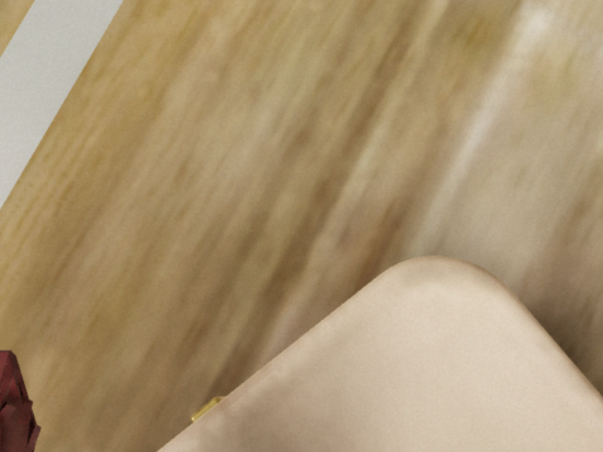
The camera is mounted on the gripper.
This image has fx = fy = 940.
What's the depth to pixel (55, 35) in centimetres? Leave out the unit.
Answer:
19.9
Compute the depth of pixel (40, 170) in camera coordinates. I need it in centimetres. Leave out the unit.
Answer:
19.4
For this image, determine the depth of pixel (302, 26). I need it in centimetres. Leave out the unit.
Answer:
19.8
From where this photo was taken, how far away is pixel (121, 312) in centimetres? Leave out the unit.
Answer:
18.9
Compute the depth of pixel (241, 167) in camera coordinates. I need it in centimetres. Leave out the unit.
Answer:
19.3
What depth does the camera see pixel (69, 128) at in centimetres? Leave out the unit.
Answer:
19.5
